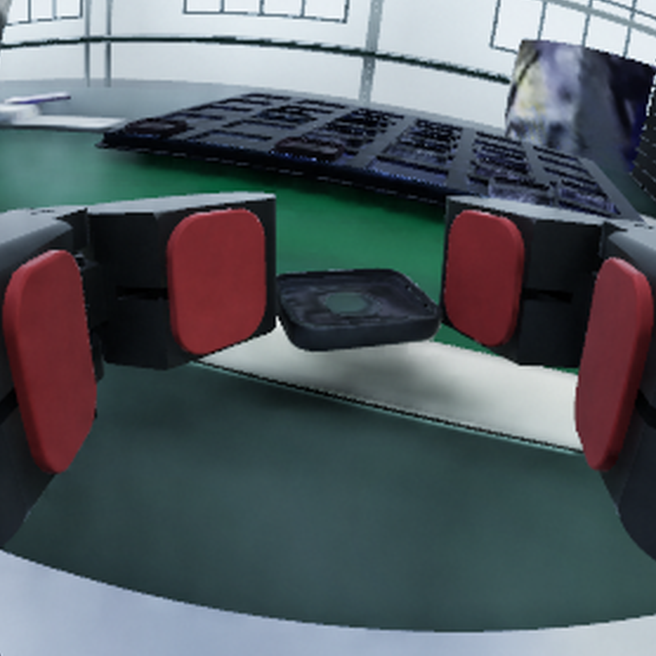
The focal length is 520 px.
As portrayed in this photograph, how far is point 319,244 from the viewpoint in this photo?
28.7 centimetres

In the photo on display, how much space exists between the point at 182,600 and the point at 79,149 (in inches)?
17.18

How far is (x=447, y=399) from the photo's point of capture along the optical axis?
0.17m

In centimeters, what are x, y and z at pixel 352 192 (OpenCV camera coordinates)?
(1.9, -10.0, 37.5)

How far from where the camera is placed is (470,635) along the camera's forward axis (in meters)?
0.10

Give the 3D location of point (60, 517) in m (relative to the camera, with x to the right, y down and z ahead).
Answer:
(-0.068, 0.049, 0.114)

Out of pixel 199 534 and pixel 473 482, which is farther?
pixel 473 482

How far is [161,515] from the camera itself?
4.77 inches

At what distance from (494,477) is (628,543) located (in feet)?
0.16

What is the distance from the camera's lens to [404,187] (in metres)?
0.35

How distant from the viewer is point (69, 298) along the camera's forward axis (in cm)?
8.0

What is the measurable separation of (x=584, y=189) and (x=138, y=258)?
1.345 ft

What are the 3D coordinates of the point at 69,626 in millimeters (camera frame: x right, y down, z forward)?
(-55, 64, 89)

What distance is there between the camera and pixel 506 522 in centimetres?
13.2

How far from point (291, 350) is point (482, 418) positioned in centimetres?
7.1

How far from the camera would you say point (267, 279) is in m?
0.14

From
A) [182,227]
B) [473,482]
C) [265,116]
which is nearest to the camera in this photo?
[182,227]

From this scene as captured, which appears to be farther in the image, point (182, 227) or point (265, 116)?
point (265, 116)

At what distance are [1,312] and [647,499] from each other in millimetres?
96

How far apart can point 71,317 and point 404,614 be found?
0.10 metres

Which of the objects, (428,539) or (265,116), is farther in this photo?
(265,116)

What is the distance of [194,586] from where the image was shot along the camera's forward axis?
106 mm

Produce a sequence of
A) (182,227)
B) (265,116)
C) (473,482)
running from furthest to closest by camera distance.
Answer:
(265,116), (473,482), (182,227)
